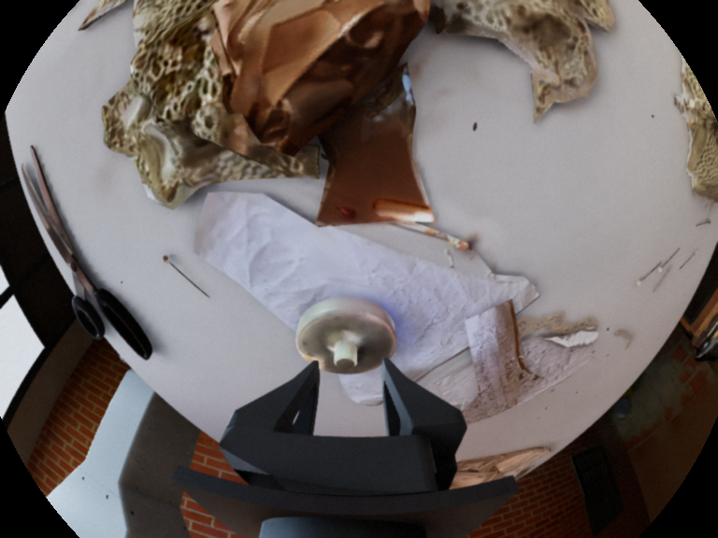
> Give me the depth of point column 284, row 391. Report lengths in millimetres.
around 104 millimetres
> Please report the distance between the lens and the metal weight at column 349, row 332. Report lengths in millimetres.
around 167 millimetres
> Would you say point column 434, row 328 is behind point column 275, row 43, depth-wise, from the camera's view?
yep
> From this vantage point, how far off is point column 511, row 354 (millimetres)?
around 206 millimetres
